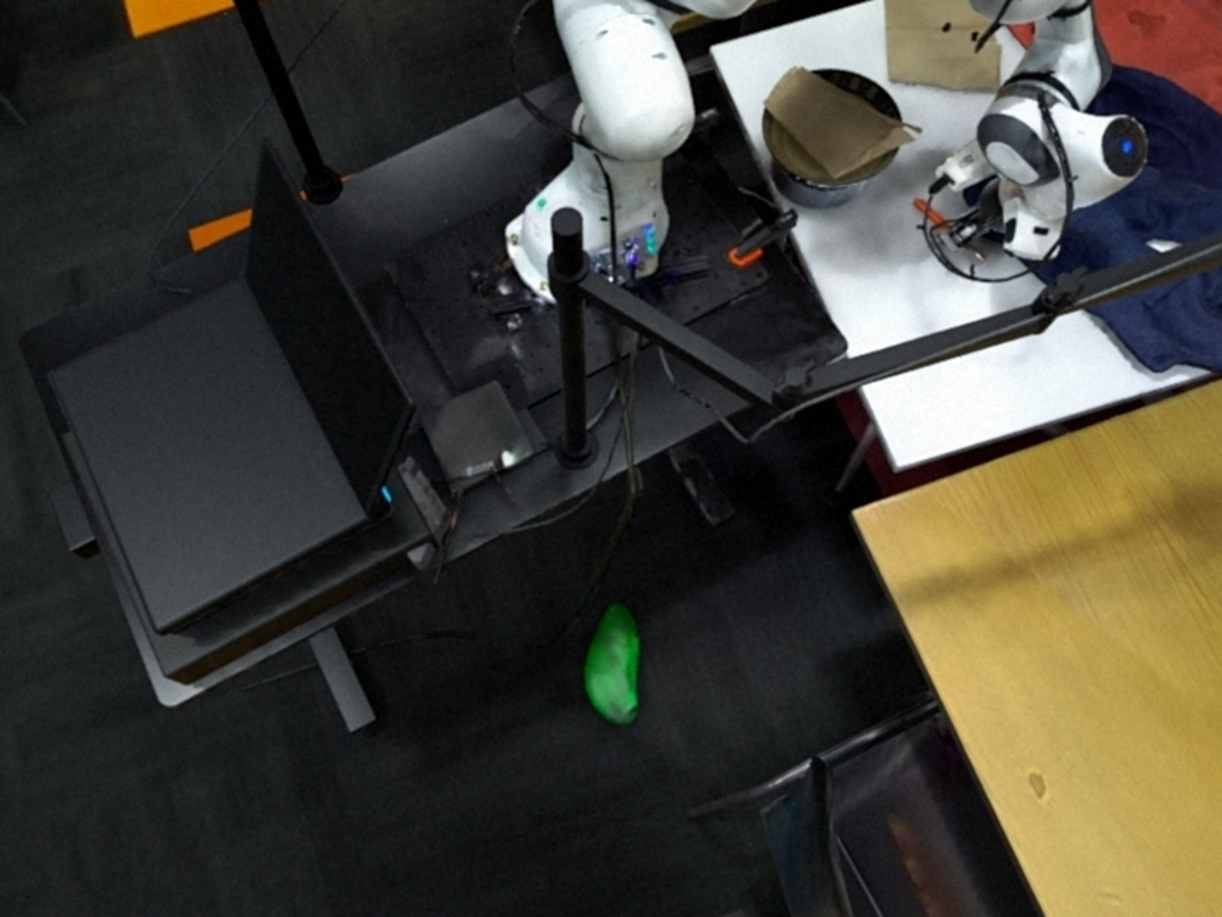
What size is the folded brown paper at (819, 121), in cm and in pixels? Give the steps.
Real size ≈ 18.4 cm
Opposite edges: (768, 95), (881, 154)
Size in pixels = √((881 − 768)² + (154 − 95)²) = 127 px
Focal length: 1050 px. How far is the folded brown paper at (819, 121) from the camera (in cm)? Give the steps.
Depth = focal length × real size / size in pixels = 1050 × 18.4 / 127 = 152.1 cm
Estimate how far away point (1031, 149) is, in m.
1.229
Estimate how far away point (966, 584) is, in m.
1.383
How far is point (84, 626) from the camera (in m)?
2.192
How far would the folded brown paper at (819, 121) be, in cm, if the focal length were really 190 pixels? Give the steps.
Depth = focal length × real size / size in pixels = 190 × 18.4 / 127 = 27.5 cm
